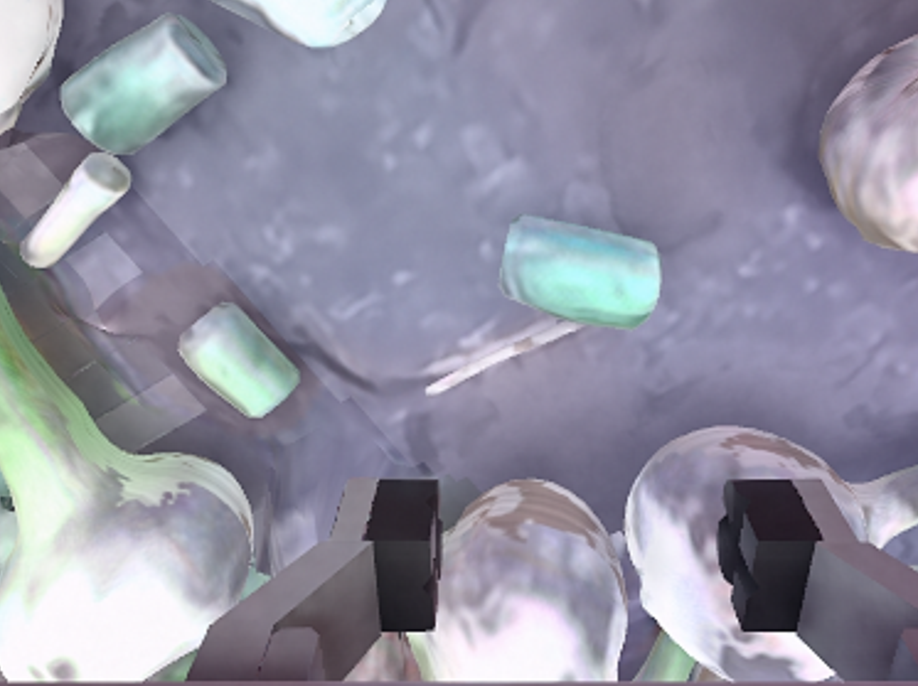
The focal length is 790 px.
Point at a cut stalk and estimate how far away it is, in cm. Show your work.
Location: (156, 84)
Edges: (79, 132), (206, 37)
Span in the image = √((206 - 79)² + (132 - 37)²) = 159 px
Real span ≈ 3.4 cm
Depth = focal length × real span / span in the image = 790 × 3.4 / 159 = 16.9 cm
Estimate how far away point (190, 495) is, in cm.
19.2
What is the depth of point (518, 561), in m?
0.17
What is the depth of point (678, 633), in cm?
18.5
